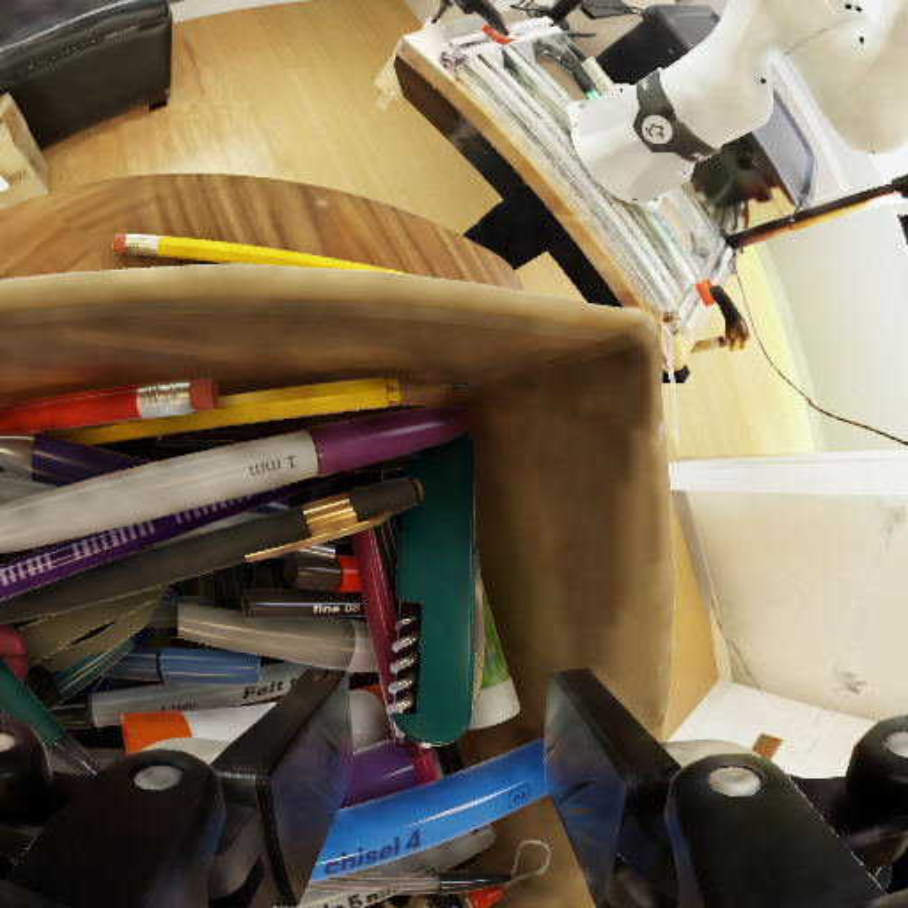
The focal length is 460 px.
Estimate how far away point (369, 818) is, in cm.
8.1
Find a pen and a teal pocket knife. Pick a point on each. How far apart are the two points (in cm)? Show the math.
Pen: pixel (481, 880), depth: about 10.2 cm
Teal pocket knife: pixel (453, 602), depth: about 11.4 cm
Offset in the image plane: about 10.0 cm
Depth offset = 11.4 - 10.2 = 1.2 cm
Total distance = sqrt(offset in the image plane^2 + depth offset^2) = sqrt(10.0^2 + 1.2^2) = 10.1 cm
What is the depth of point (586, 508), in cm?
10.3
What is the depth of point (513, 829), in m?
0.134
